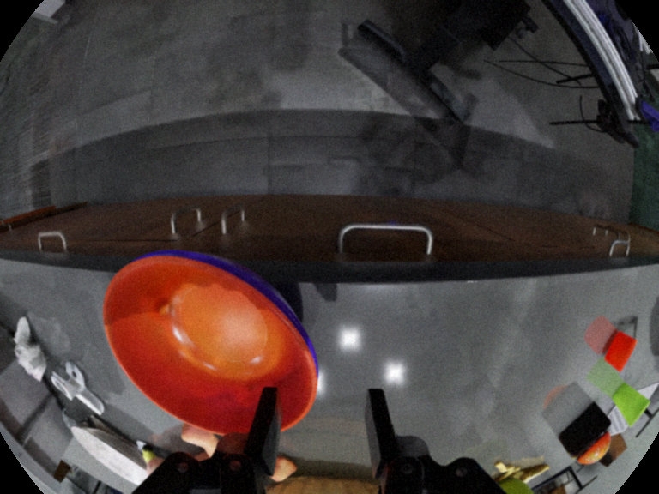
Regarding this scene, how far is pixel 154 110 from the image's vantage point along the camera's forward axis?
90.0 centimetres

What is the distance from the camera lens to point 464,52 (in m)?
0.853

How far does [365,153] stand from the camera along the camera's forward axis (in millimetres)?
1003

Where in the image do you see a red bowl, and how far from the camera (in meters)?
[217, 328], 0.169 meters

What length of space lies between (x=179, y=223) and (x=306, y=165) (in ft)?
2.207

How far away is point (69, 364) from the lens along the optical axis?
191mm

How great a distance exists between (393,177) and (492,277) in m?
0.926

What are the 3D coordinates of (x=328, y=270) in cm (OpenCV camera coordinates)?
(-0.1, 1.7, 18.5)

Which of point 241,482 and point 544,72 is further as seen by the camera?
point 544,72

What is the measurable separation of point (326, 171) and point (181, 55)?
0.899m

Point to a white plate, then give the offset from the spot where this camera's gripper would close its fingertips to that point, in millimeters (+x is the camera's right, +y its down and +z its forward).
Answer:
(126, 460), offset (-394, 347, 163)

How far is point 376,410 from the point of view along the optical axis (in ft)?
0.291

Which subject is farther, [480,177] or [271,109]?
[480,177]

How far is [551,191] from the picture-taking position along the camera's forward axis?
41.35 inches

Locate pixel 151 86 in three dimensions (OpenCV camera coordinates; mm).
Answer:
(-841, -760, 861)

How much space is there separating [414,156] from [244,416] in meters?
1.072

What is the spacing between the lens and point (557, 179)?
3.378 feet

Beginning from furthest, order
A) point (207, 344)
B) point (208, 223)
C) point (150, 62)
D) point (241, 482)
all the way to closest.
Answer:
point (150, 62) > point (208, 223) > point (207, 344) > point (241, 482)

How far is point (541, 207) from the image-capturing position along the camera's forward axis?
1.076m
